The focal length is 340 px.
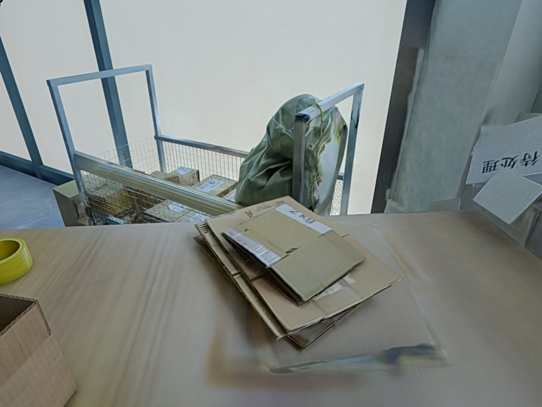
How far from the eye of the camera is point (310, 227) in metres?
0.60

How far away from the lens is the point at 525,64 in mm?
765

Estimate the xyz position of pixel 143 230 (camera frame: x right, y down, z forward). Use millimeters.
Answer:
(-278, 58, 734)

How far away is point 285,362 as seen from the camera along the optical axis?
1.482 feet

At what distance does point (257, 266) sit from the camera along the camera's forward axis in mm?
543

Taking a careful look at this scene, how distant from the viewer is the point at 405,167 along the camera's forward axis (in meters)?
1.20

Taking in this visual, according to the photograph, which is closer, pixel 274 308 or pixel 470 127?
pixel 274 308

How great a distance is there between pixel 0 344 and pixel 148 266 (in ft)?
1.04

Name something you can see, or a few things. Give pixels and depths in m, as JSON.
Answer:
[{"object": "small flat carton", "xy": [294, 256], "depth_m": 0.535}, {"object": "grey wire mesh rack", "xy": [104, 170], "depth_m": 1.364}]

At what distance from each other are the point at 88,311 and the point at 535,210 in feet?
2.73

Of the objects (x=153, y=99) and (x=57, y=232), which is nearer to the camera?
(x=57, y=232)

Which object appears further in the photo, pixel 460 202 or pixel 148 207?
pixel 148 207

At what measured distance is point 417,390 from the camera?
16.52 inches

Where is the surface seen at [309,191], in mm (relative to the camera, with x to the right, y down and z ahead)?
(109, -35, 956)

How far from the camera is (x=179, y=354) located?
46.2 centimetres

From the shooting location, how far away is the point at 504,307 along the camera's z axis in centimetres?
54.3

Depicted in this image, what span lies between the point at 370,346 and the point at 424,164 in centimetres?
77.0

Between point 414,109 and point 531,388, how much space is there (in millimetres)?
906
